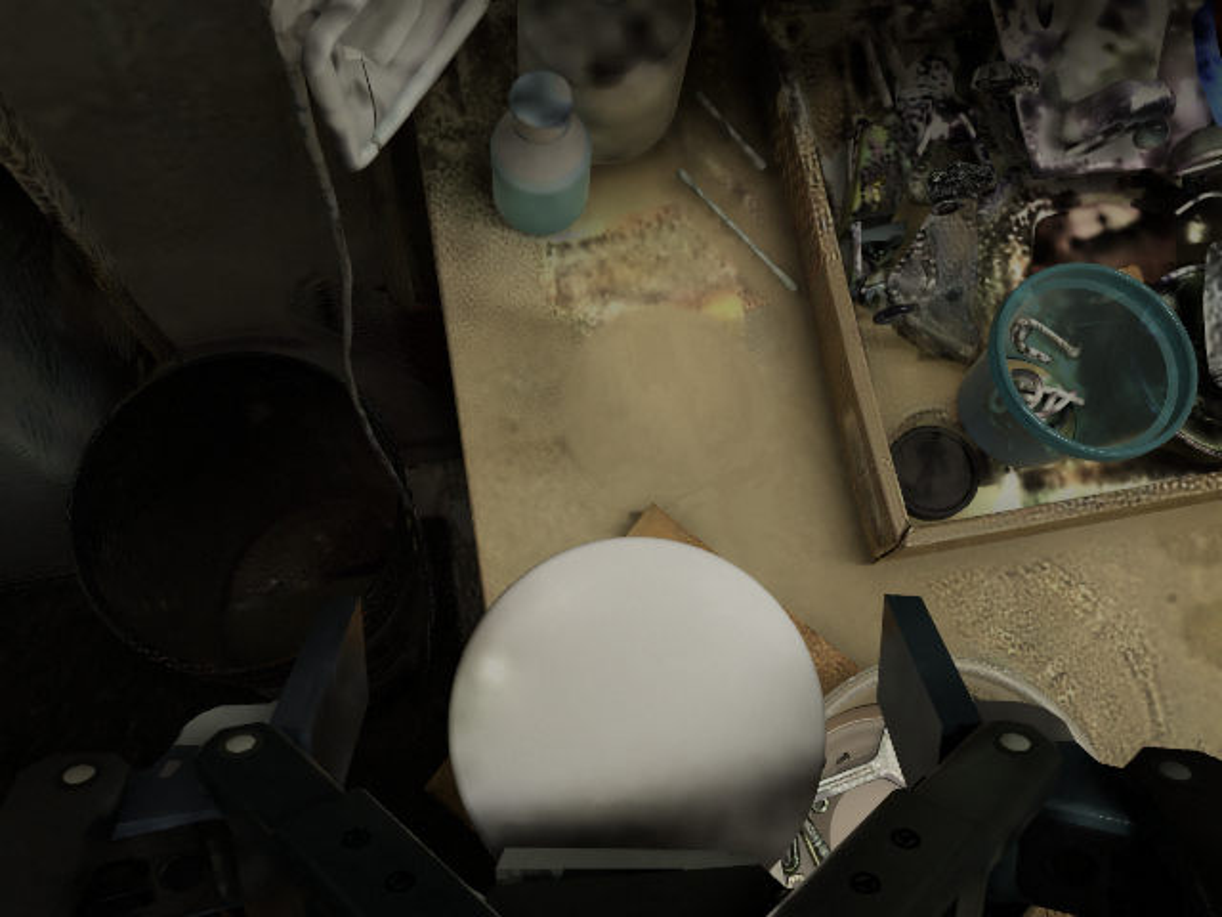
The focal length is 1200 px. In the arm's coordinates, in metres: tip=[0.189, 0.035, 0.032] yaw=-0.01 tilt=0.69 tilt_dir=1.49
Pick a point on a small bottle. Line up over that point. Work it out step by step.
Small bottle: at (545, 193)
Spot straight below the gripper: (612, 632)
Error right in the image ≈ -0.016 m
Error up in the image ≈ 0.200 m
Image right, in the arm's axes = (cos(yaw), sin(yaw)) = (cos(-0.01), sin(-0.01)) = (1.000, -0.010)
Image up, in the arm's axes = (-sin(yaw), cos(yaw)) = (0.010, 1.000)
Move = error right × image right + error up × image up = -0.016 × (1.000, -0.010) + 0.200 × (0.010, 1.000) = (-0.014, 0.200) m
New position = tip + move = (0.189, 0.035) + (-0.014, 0.200) = (0.175, 0.235) m
Distance to move = √((-0.014)² + 0.200²) = 0.200 m
Lined up before the move (within 0.02 m)? 0.200 ≥ 0.02, so no
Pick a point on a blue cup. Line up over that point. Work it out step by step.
Blue cup: at (1148, 358)
Spot straight below the gripper: (612, 632)
Error right in the image ≈ 0.218 m
Error up in the image ≈ 0.132 m
Image right, in the arm's axes = (cos(yaw), sin(yaw)) = (cos(-0.01), sin(-0.01)) = (1.000, -0.010)
Image up, in the arm's axes = (-sin(yaw), cos(yaw)) = (0.010, 1.000)
Move = error right × image right + error up × image up = 0.218 × (1.000, -0.010) + 0.132 × (0.010, 1.000) = (0.219, 0.130) m
New position = tip + move = (0.189, 0.035) + (0.219, 0.130) = (0.408, 0.165) m
Distance to move = √(0.219² + 0.130²) = 0.255 m
Lined up before the move (within 0.02 m)? 0.255 ≥ 0.02, so no
